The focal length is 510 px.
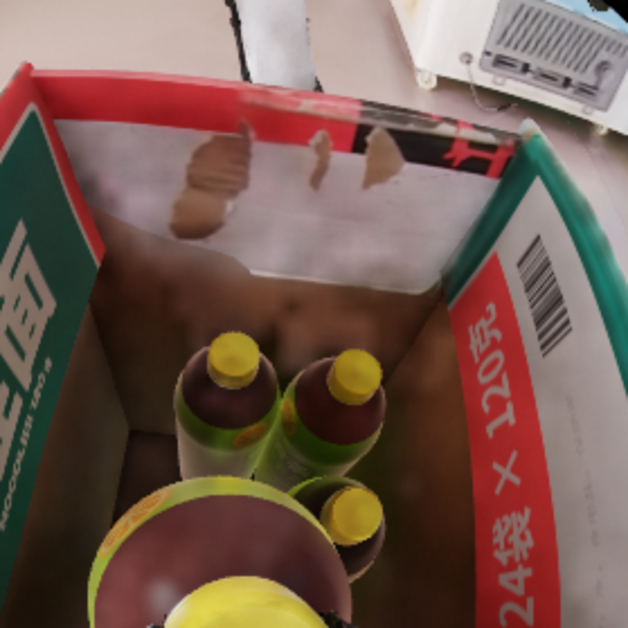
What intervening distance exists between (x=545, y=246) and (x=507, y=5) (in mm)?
865

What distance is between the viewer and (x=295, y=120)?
19.8 centimetres

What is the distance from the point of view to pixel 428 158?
0.22 meters

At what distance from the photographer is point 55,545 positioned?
0.26 m

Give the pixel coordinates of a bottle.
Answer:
[232, 433]

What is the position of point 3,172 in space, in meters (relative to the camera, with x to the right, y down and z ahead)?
(-0.108, -0.051, 0.149)

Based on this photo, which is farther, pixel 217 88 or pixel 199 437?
pixel 199 437

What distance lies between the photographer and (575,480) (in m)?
0.16

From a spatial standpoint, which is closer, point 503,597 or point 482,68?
point 503,597

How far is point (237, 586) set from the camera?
0.263ft

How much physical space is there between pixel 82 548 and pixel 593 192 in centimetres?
106.6

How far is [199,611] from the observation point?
7.2cm

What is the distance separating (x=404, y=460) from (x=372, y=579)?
94 millimetres

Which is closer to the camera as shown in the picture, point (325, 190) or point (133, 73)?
point (133, 73)

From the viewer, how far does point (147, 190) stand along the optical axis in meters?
0.23

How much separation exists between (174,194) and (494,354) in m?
0.17

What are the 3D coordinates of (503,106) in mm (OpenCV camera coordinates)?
(451, -446, 1036)

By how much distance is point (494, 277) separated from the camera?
0.23 m
